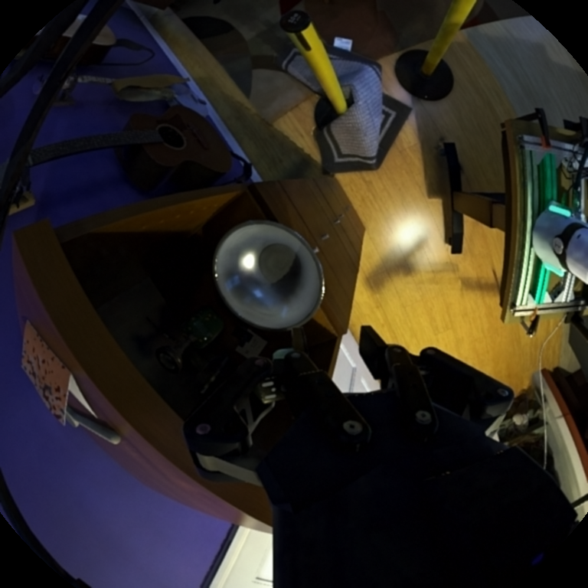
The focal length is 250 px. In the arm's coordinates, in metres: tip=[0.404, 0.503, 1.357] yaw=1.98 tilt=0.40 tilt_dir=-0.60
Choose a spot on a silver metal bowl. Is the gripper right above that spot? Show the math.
Silver metal bowl: at (252, 279)
Where the gripper would land: (368, 195)
Gap right in the image ≈ -0.192 m
Gap up in the image ≈ -0.093 m
Image right, in the arm's axes = (cos(yaw), sin(yaw)) = (cos(1.98), sin(1.98)) = (-0.398, 0.917)
Image up, in the arm's axes = (-sin(yaw), cos(yaw)) = (-0.917, -0.398)
Move = gap right × image right + gap up × image up = -0.192 × (-0.398, 0.917) + (-0.093) × (-0.917, -0.398) = (0.162, -0.139) m
New position = tip + move = (0.404, 0.503) + (0.162, -0.139) = (0.566, 0.364) m
Length of the move = √(0.162² + (-0.139)²) = 0.213 m
Lined up (within 0.02 m)? 0.213 ≥ 0.02, so no
